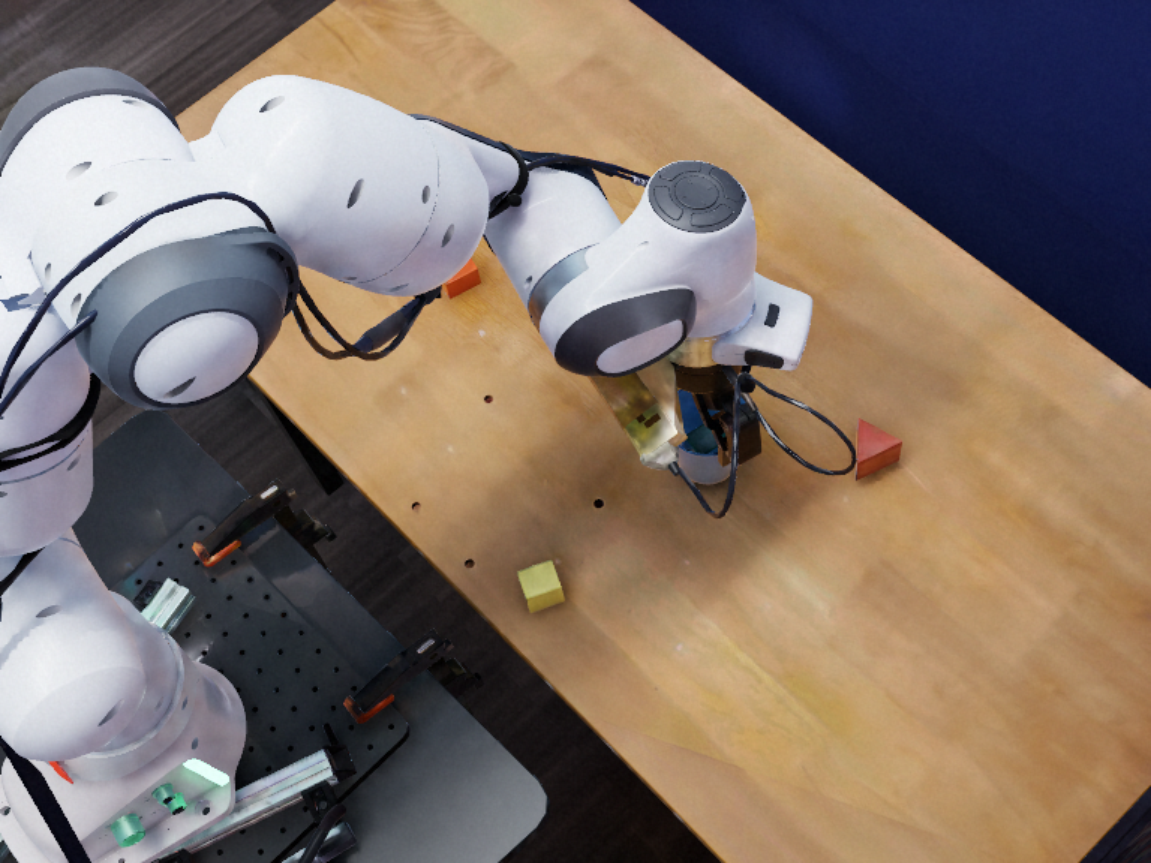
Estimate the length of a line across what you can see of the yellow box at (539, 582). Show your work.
Real span ~ 4.1 cm
Opposite edges: (534, 565), (548, 606)
Span in the image = sqrt((548 - 534)**2 + (606 - 565)**2) = 43 px
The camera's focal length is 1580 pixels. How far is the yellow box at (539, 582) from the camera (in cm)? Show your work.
Distance = focal length * real span / span in the image = 1580 * 4.1 / 43 = 150.7 cm
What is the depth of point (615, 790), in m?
2.103
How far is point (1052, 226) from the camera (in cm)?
172.0
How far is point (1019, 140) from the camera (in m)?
1.671
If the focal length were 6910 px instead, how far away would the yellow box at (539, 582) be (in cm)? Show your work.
Distance = focal length * real span / span in the image = 6910 * 4.1 / 43 = 658.9 cm
